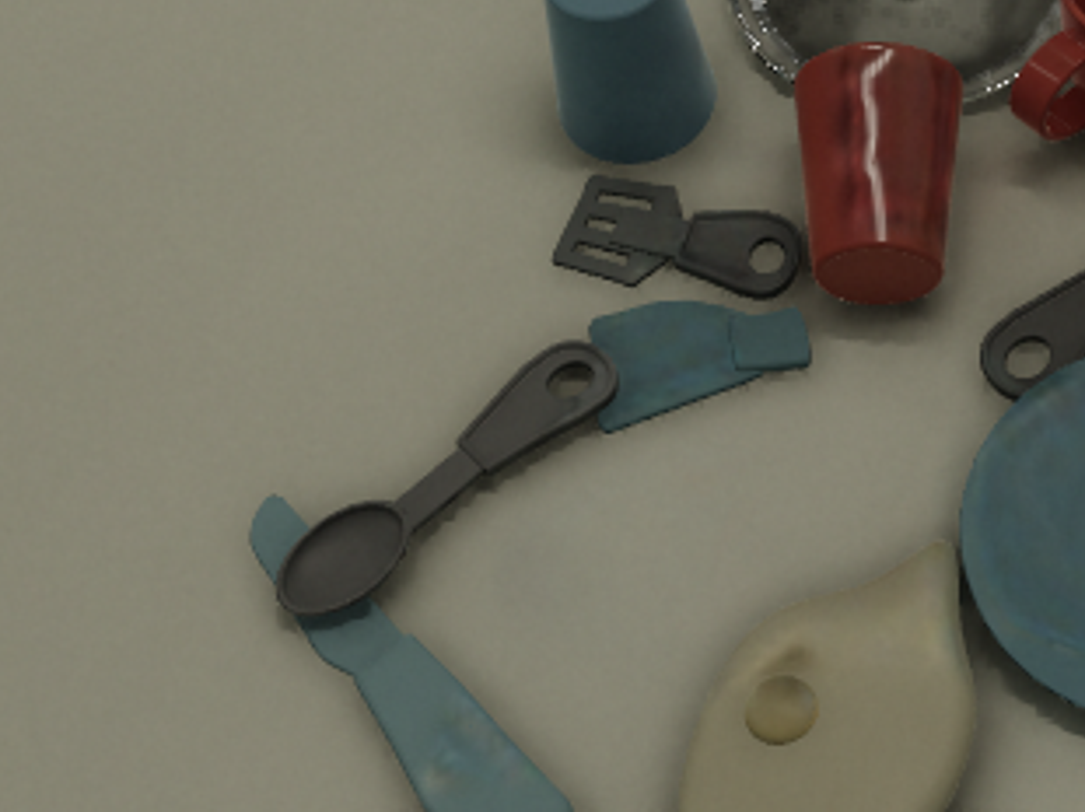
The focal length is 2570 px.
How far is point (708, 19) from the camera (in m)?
0.69
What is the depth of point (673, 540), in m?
0.60
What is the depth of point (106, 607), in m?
0.61
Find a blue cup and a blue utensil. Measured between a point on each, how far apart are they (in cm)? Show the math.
Blue cup: at (635, 26), depth: about 62.6 cm
Blue utensil: at (456, 736), depth: about 57.7 cm
Difference in the image plane: about 16.9 cm
Depth difference = 62.6 - 57.7 = 4.9 cm
Total distance = sqrt(difference in the image plane^2 + depth difference^2) = sqrt(16.9^2 + 4.9^2) = 17.6 cm
